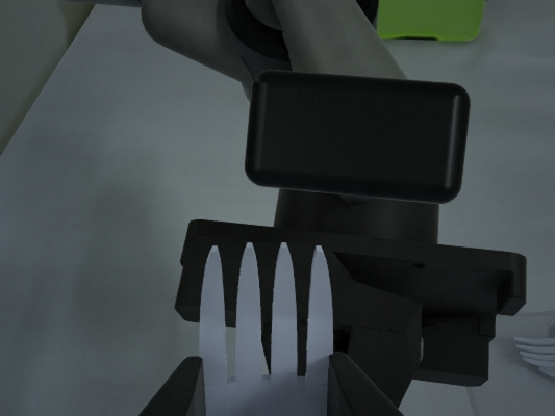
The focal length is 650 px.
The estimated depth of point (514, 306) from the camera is 18.8 cm.
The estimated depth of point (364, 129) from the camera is 12.1 cm.
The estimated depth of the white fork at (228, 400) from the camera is 11.6 cm.
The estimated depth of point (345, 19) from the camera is 21.9 cm.
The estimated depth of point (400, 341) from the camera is 17.6 cm.
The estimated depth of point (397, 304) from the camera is 18.3 cm.
